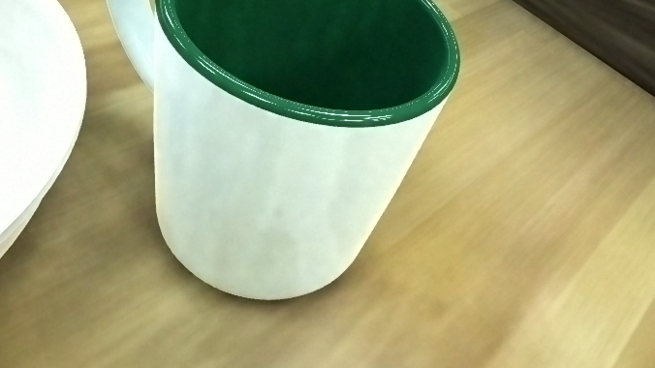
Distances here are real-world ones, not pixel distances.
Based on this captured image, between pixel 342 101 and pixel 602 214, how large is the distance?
0.426ft

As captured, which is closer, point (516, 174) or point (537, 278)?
point (537, 278)

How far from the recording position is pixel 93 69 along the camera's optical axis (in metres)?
0.22

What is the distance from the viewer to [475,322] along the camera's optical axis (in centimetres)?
18.8

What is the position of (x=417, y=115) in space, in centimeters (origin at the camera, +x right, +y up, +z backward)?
(1.9, 1.5, -11.8)

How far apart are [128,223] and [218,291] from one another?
0.121ft

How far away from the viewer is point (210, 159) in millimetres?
126

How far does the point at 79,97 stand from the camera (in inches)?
5.68

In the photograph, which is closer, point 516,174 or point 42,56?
point 42,56

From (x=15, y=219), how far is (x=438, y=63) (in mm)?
102

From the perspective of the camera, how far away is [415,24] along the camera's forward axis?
152mm

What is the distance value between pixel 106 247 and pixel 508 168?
0.16 meters

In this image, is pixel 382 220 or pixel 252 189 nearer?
pixel 252 189

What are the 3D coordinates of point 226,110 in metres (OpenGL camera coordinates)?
(-0.020, 0.015, -0.113)

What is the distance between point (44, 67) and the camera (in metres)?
0.17

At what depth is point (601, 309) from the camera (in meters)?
0.20

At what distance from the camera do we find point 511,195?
9.10 inches
